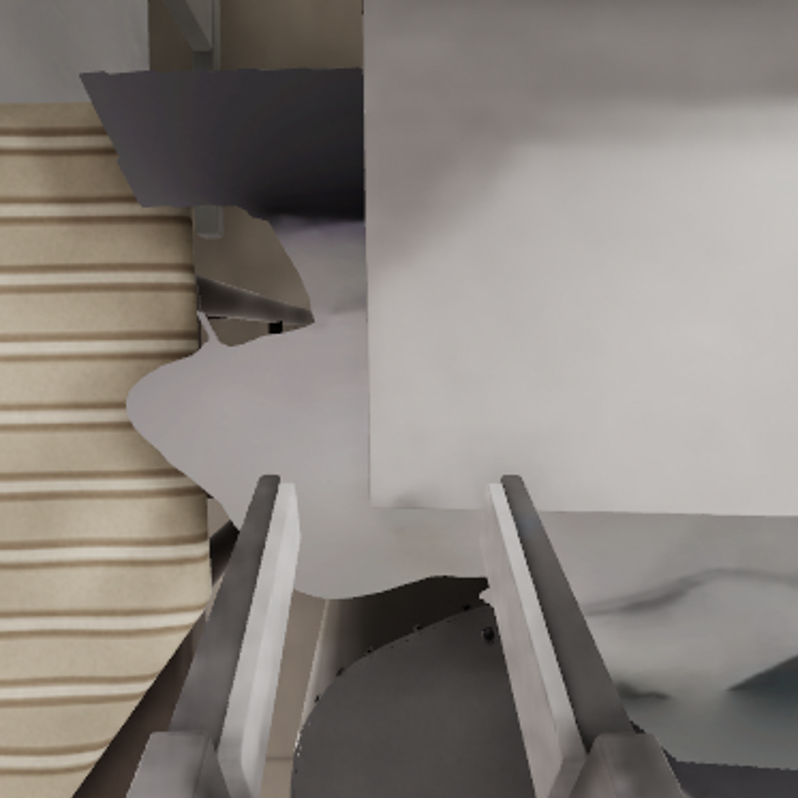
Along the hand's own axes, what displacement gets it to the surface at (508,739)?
9.3 cm right, 33.7 cm down, 9.6 cm forward

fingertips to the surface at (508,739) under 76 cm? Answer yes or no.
Yes

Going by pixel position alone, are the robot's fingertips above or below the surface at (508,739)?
Above

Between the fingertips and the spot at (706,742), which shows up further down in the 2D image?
The spot at (706,742)

